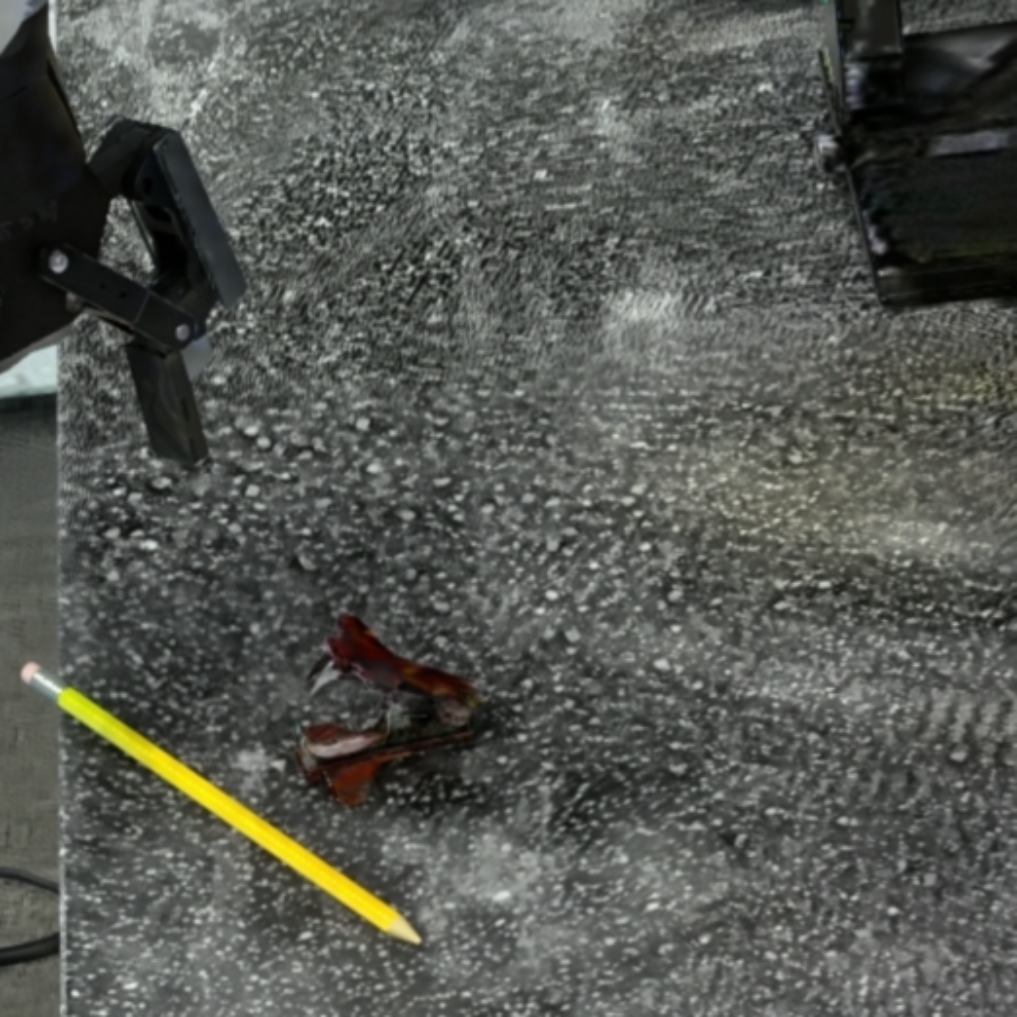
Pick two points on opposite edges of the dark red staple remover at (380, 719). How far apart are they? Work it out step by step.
True size ~ 5.0 cm
Edge pixels: (336, 802), (412, 660)
Size in the image = sqrt((412 - 336)**2 + (802 - 660)**2) = 161 px
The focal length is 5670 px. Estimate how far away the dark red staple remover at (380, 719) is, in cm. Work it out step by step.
Depth = focal length * true size / size in the image = 5670 * 5.0 / 161 = 176.1 cm
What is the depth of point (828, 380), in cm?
189.3
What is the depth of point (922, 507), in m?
1.831
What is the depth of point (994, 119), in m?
1.977
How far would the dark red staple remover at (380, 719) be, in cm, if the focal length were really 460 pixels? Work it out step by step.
Depth = focal length * true size / size in the image = 460 * 5.0 / 161 = 14.3 cm
